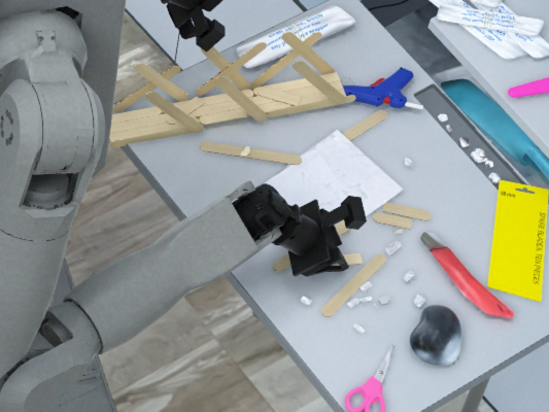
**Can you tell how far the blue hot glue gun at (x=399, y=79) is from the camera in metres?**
3.59

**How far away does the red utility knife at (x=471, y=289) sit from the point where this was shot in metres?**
3.38

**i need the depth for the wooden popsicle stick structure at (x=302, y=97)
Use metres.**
3.55

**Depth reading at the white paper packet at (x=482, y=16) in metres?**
3.55

